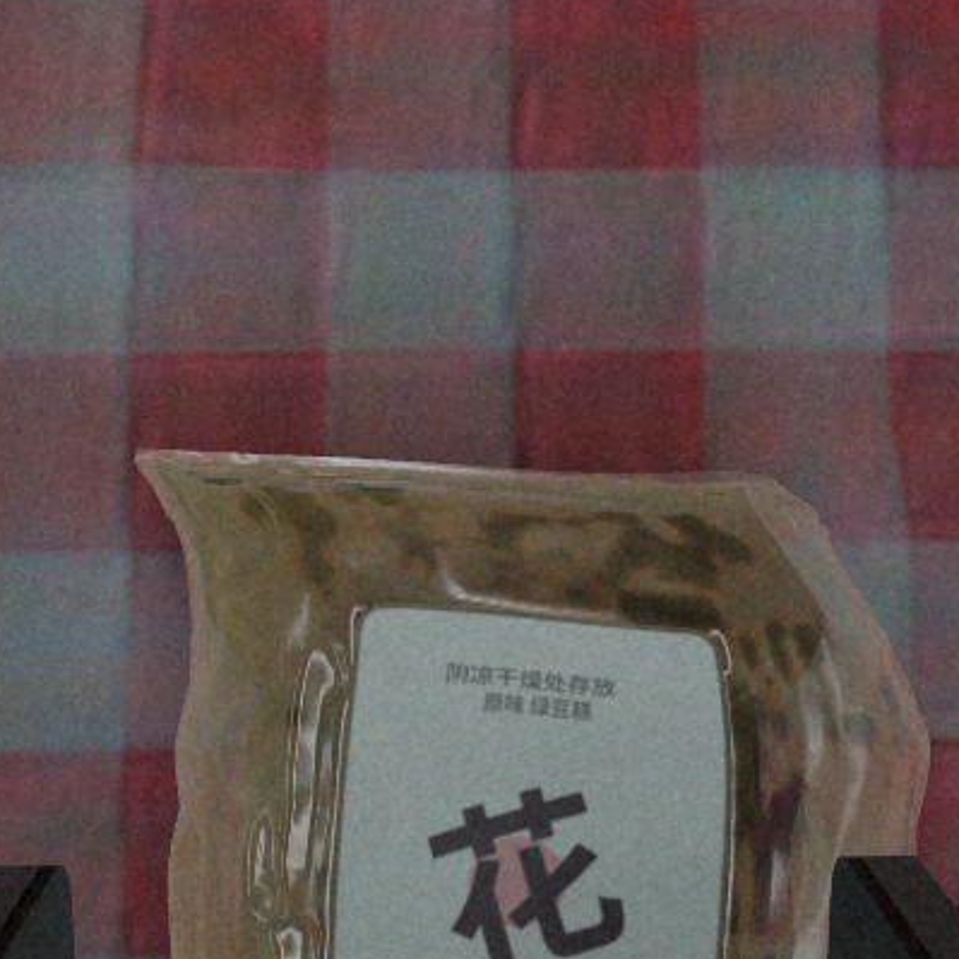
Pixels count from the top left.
<question>Measure how far the point at (594, 952) is from the gripper's fingertips.</question>
<answer>4.0 centimeters</answer>
<question>Need the left-right offset of the point at (698, 647) wrt the fingertips.</question>
<answer>right by 3.0 centimeters</answer>
<question>Along the line the hand is pointing, how far ahead of the fingertips does the point at (698, 647) lie?</question>
<answer>4.4 centimeters</answer>
<question>Work out whether, in its camera frame, the gripper shifts up or down to point straight at the point at (698, 647).</question>
<answer>up</answer>
